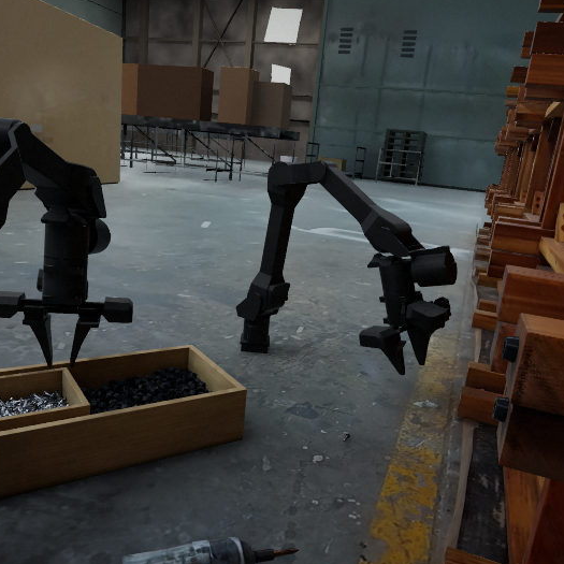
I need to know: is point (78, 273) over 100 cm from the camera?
No

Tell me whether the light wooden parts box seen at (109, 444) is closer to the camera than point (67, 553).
No

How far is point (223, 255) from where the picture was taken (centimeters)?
Around 218.9 cm

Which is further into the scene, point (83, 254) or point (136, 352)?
Point (136, 352)

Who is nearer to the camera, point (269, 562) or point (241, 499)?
Point (269, 562)

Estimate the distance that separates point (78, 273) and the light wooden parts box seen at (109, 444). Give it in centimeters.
Around 23.0 cm

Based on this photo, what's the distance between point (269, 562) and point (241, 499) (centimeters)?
Around 11.1 cm

